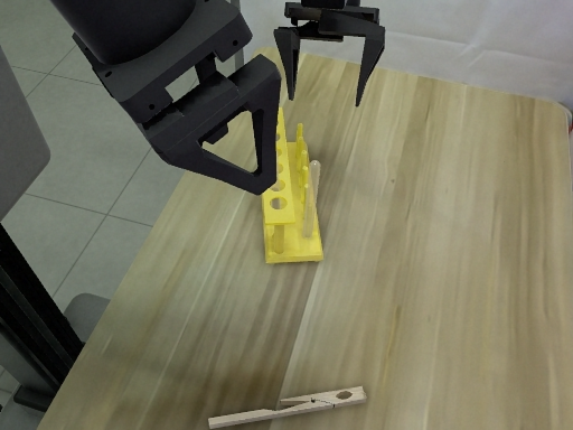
Q: Roughly how far is the translucent test tube at (311, 198) from the wooden test tube holder at (332, 396) in the actual scene, in inches? Reply in plain English.
A: It comes to 9.5 in.
Q: which of the translucent test tube at (311, 198) and the point at (176, 176) does the camera see from farther away
Reply in plain English.
A: That's the point at (176, 176).
Q: Out of the point at (194, 185) and the wooden test tube holder at (332, 396), which is closer in? Reply in plain English.
A: The nearer one is the wooden test tube holder at (332, 396).
Q: Ranking the point at (107, 109) and the point at (463, 252) by distance from the camera, which comes out farther? Reply in plain English.
A: The point at (107, 109) is further away.
